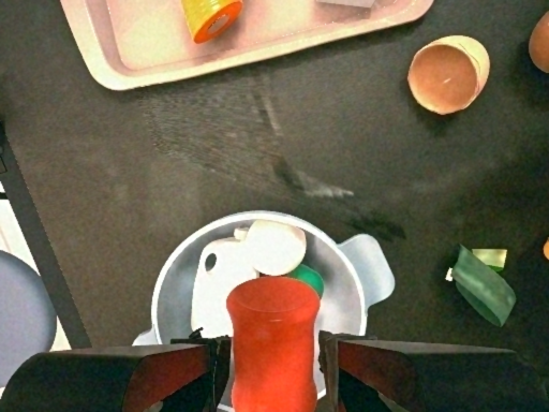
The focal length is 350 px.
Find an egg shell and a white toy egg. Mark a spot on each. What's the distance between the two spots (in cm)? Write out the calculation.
Egg shell: at (440, 78), depth ≈ 22.6 cm
White toy egg: at (281, 255), depth ≈ 19.9 cm
Offset in the image plane ≈ 15.2 cm
Depth offset = 22.6 - 19.9 = 2.7 cm
Straight-line distance = sqrt(offset in the image plane^2 + depth offset^2) = sqrt(15.2^2 + 2.7^2) = 15.4 cm
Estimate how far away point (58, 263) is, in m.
0.250
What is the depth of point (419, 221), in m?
0.241
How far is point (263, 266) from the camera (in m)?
0.204
